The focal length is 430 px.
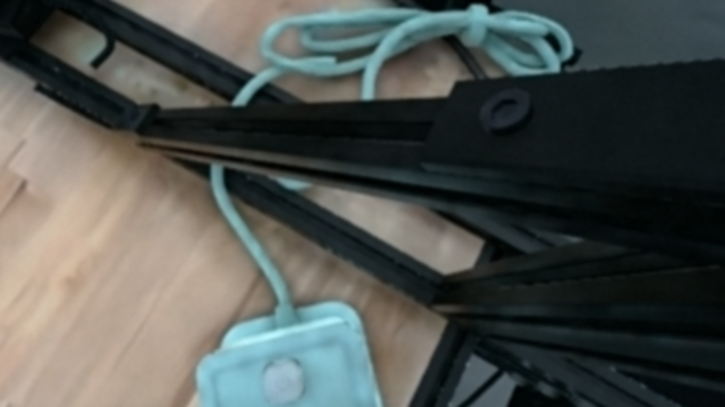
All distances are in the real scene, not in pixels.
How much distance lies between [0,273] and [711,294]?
1.074ft

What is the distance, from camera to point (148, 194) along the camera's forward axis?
26.6 centimetres

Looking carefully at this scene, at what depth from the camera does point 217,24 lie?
0.977 ft

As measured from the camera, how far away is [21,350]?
238 millimetres

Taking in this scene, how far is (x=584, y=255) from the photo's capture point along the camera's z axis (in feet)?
0.389

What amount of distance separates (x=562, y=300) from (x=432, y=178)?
5.3 cm

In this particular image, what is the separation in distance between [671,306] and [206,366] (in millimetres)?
149

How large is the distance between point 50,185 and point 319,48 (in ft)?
0.651

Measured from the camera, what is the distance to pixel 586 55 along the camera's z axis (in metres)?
1.319

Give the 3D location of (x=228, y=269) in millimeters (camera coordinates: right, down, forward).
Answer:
(-85, 40, 261)

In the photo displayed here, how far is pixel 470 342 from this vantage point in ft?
0.877

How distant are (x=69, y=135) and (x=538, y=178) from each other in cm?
30.3

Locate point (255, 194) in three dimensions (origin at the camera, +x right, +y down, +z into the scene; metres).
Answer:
(-0.066, -0.006, 0.253)

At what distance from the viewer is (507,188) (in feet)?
0.261

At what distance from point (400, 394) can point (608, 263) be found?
174 mm

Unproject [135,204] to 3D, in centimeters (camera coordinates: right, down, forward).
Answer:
(-14.8, 0.0, 26.3)

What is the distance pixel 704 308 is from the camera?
3.05 inches

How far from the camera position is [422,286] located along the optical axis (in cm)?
25.7
